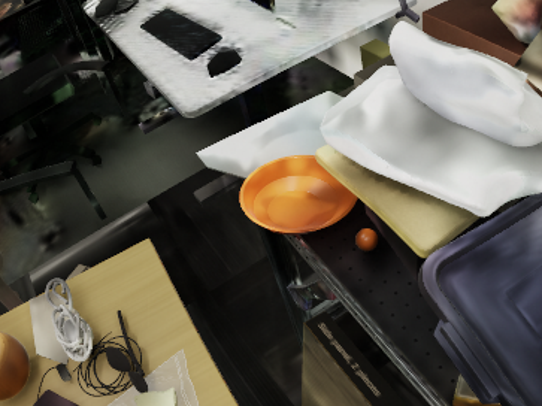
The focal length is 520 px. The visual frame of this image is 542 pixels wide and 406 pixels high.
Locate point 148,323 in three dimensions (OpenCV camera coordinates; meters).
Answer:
(-0.198, 0.195, 0.819)

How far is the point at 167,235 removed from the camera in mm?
2014

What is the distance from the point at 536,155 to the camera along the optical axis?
610mm

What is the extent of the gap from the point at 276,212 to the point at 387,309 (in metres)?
0.256

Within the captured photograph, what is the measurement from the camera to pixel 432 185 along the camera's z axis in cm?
61.2

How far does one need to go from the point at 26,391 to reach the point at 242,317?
3.202 ft

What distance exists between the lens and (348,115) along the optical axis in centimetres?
74.8

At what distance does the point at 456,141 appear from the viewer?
649 mm

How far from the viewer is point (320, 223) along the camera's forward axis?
2.655 feet

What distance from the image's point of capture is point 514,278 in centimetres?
58.4

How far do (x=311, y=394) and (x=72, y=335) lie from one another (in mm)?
481

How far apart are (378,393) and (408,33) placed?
564mm

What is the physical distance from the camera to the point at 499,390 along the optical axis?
0.499 m

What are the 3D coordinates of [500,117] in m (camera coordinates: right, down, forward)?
(0.282, -0.105, 0.595)

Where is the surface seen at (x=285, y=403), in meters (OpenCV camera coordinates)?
(0.041, 0.582, 1.446)

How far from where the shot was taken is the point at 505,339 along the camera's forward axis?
539 mm
